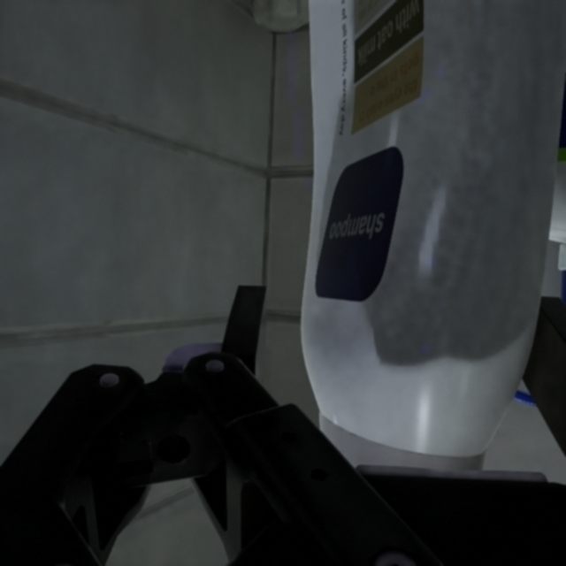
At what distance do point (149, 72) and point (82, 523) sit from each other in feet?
0.636

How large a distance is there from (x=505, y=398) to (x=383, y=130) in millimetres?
66

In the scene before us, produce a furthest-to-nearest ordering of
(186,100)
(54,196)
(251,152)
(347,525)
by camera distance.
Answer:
(251,152), (186,100), (54,196), (347,525)

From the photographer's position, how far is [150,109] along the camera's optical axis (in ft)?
0.851

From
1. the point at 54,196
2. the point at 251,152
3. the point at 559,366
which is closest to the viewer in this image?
the point at 559,366

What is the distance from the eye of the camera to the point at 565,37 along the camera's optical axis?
0.394 ft

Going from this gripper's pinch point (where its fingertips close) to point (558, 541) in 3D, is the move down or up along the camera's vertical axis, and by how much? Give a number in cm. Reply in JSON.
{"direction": "down", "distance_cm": 2.7}

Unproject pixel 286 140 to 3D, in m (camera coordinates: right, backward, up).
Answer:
(0.002, -0.345, 0.073)

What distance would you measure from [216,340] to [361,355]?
17.3 cm

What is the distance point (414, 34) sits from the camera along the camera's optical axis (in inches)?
5.65

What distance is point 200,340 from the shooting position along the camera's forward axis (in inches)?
11.71

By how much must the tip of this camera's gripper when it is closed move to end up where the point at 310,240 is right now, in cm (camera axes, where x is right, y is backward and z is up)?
(-2.0, -2.3, 2.1)

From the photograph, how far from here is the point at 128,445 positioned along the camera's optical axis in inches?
4.78

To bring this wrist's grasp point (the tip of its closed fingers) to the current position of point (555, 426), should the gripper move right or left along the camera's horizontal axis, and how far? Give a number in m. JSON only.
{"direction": "right", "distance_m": 0.032}

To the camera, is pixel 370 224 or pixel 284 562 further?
pixel 370 224

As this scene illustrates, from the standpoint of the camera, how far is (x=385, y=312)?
0.137 meters

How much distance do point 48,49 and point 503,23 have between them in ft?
0.492

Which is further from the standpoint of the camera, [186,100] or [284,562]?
[186,100]

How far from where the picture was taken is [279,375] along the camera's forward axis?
1.130 feet

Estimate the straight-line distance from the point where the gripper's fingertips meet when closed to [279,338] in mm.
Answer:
171

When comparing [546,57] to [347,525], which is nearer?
[347,525]

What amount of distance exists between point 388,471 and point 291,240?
0.798 feet

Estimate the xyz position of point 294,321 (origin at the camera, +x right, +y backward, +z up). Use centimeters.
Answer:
(0.6, -34.2, -2.0)

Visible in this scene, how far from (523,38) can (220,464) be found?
0.312 ft

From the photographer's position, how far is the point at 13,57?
200 millimetres

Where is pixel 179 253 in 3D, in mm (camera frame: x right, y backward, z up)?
(-43, -281, 12)

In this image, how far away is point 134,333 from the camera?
0.842ft
